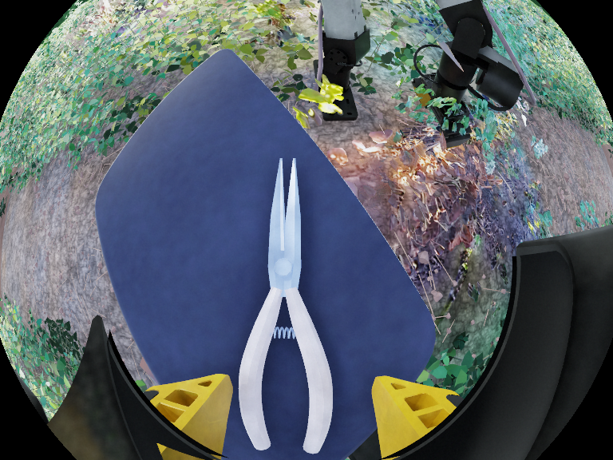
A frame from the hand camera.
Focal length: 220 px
Prompt: I need the actual distance from point column 106, row 251 to the leafy plant @ column 486, row 132, not the on-screen one. Tell me briefly.
Response: It's about 0.432 m.

Prompt: If I drew a straight line from point column 197, row 282 to point column 187, row 331, how long would it be? Tell me briefly.
Response: ~0.030 m

Prompt: Measure point column 181, row 396 to point column 156, row 283, straight line. Tell me briefly.
Response: Close to 0.070 m.

Prompt: What's the depth to point column 187, row 331? Tell me briefly.
Response: Its depth is about 0.105 m.

Prompt: Please estimate how far point column 291, row 402 lies from point column 454, row 418. Tell me briefly.
Response: 0.121 m or so.

Prompt: Less than 0.1 m from the camera: is that where the leafy plant @ column 486, row 132 is?
Response: No.

